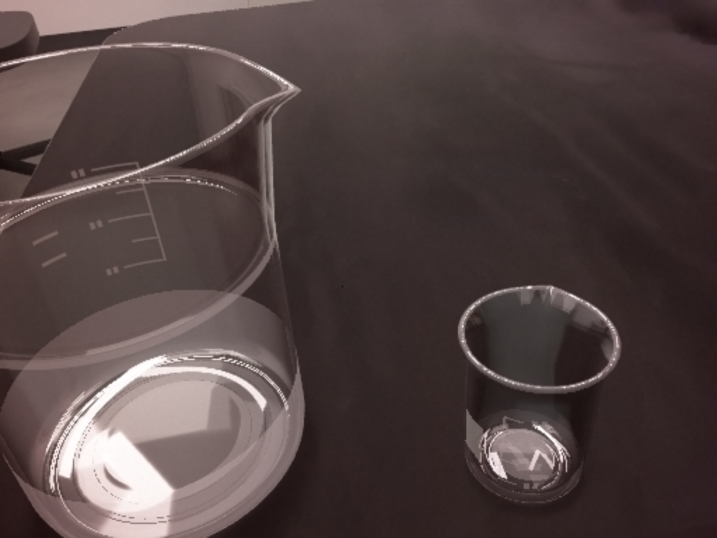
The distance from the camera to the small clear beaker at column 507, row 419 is 159 mm.
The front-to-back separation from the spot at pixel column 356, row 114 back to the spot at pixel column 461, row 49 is 92 mm.
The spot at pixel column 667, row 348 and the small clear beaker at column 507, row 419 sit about 98 mm from each other.
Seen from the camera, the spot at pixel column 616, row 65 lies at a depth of 458 mm.
